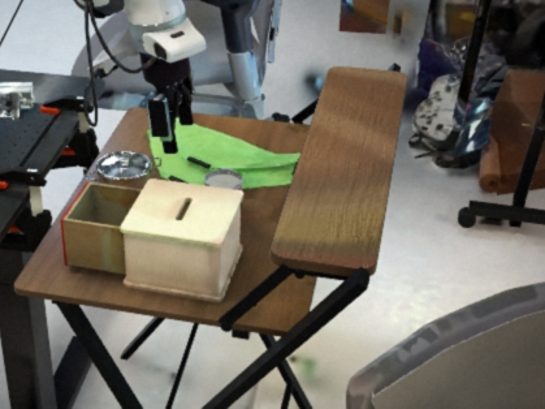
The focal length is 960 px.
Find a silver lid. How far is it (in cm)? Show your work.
Position in the image: (138, 166)
Edges: (96, 165), (151, 165)
Apparent span = 151 - 96 = 55 px
Physical span ≈ 9.9 cm
Depth = focal length × physical span / apparent span = 960 × 9.9 / 55 = 172.8 cm
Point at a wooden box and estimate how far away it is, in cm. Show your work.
Position in the image: (154, 246)
Edges: (61, 223), (243, 248)
Apparent span = √((243 - 61)² + (248 - 223)²) = 184 px
Physical span ≈ 29.1 cm
Depth = focal length × physical span / apparent span = 960 × 29.1 / 184 = 151.8 cm
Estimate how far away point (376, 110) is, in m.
1.662
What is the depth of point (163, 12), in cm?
142.4
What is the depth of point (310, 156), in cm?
153.2
